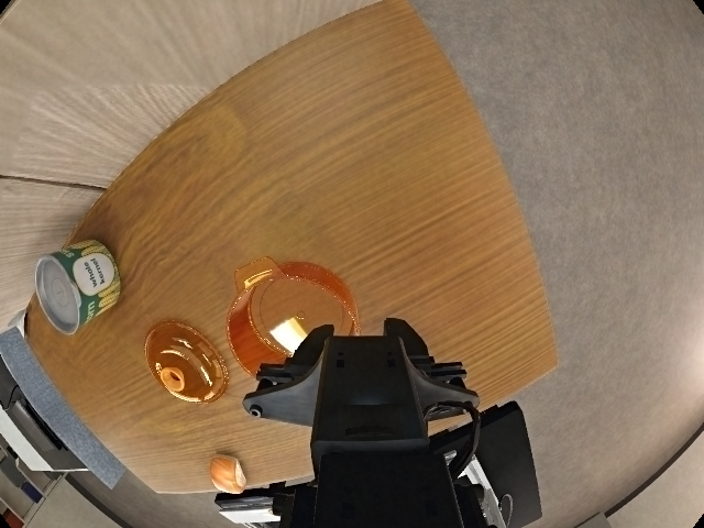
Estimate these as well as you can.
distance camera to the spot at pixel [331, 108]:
17.0 cm
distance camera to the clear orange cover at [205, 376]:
20.8 cm
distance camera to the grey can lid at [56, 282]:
15.1 cm
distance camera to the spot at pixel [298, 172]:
18.2 cm
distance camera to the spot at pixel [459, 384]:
12.2 cm
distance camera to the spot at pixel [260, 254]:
19.7 cm
